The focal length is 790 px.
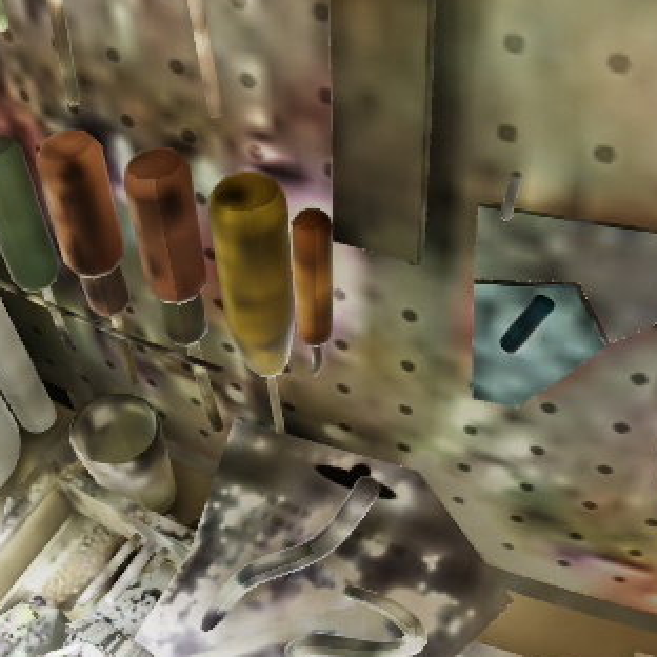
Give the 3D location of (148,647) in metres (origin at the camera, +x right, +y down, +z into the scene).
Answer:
(-0.060, 0.115, 0.261)

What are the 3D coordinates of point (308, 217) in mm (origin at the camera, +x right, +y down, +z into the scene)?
(-6, -31, 221)

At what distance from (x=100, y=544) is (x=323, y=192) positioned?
20.2cm

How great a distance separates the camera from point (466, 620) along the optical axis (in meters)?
0.259

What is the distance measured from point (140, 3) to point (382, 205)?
0.306 feet

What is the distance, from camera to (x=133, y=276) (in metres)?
0.315

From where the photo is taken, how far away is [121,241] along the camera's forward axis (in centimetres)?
28.2

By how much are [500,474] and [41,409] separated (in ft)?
0.727

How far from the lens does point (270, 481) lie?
0.977 ft

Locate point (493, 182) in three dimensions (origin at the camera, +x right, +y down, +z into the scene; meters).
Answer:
(0.044, -0.038, 0.204)

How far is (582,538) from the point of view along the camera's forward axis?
0.304m

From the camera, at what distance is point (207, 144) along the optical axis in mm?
242

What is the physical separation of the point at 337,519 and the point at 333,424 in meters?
0.075

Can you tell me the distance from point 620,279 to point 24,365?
269 millimetres

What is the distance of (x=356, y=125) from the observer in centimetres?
19.5

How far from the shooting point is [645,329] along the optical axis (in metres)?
0.216

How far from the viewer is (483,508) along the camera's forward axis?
0.319 meters
